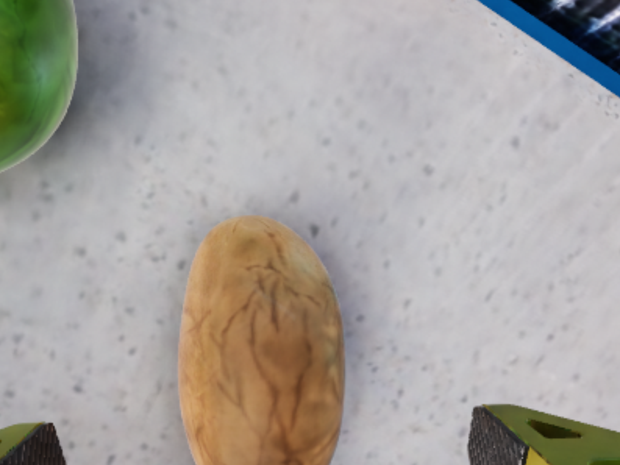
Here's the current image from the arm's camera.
Q1. please estimate depth for the brown potato near [266, 356]
(in inches) No need to be exact.
A1. 5

Q2. What's the camera-distance offset of point [548, 406] beyond point [69, 25], in inches? No need to be exact.
A2. 3

Q3. Can you tell how far point [217, 266] is from the camera, in inches? No need to be exact.
A3. 6

Q4. Please report the distance between the lens and point [428, 269]. (in inches) No need to be exact.
A4. 8

